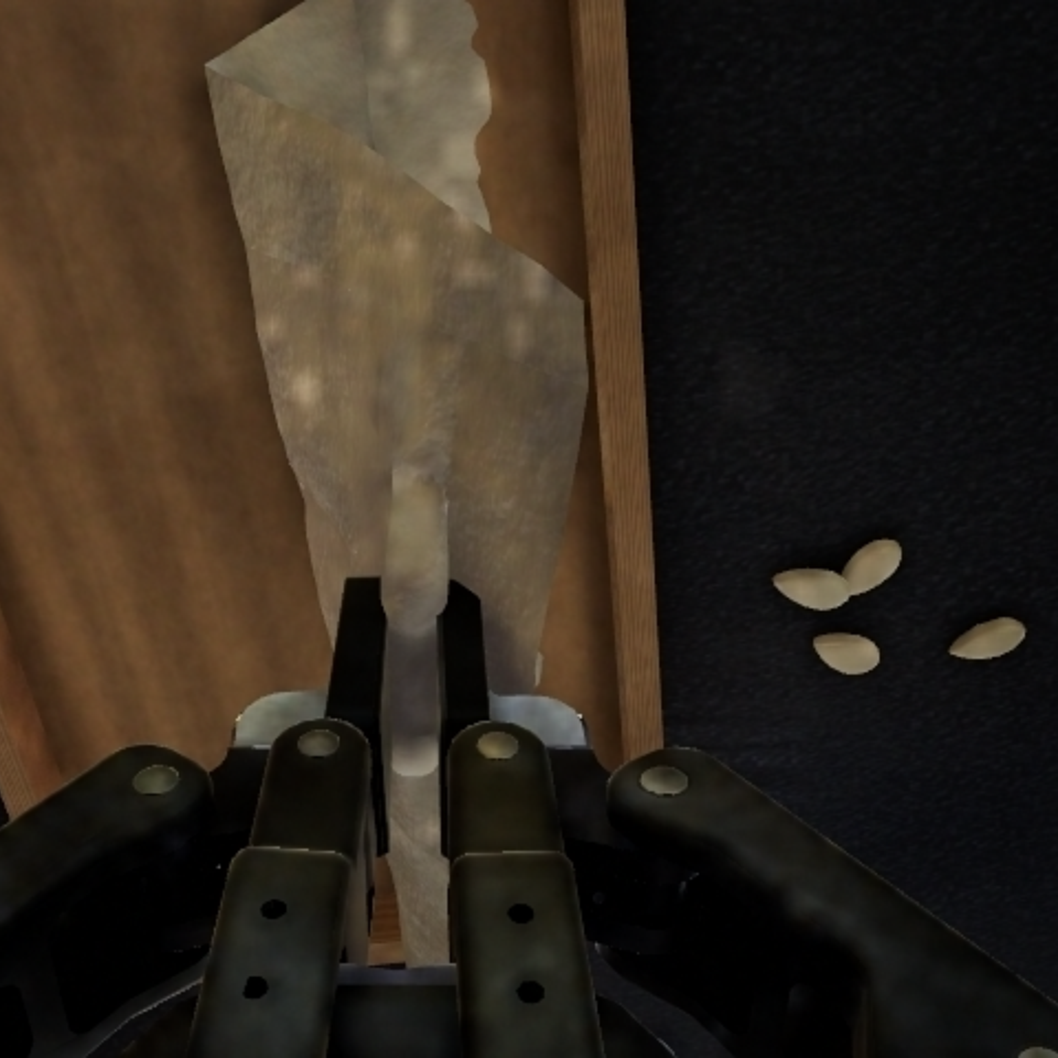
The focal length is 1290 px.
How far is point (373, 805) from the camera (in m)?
0.165
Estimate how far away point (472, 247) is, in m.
0.165
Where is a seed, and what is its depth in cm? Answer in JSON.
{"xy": [977, 638], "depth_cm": 32.1}
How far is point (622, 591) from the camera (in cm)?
28.7
